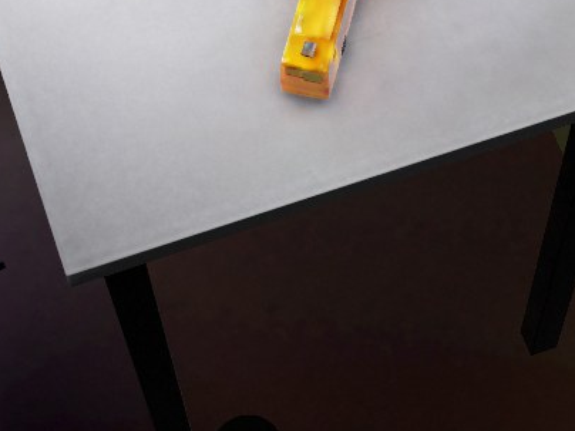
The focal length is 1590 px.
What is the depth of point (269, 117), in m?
1.462
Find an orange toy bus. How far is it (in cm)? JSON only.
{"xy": [312, 37], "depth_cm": 144.1}
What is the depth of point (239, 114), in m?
1.460
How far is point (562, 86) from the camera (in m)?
1.505
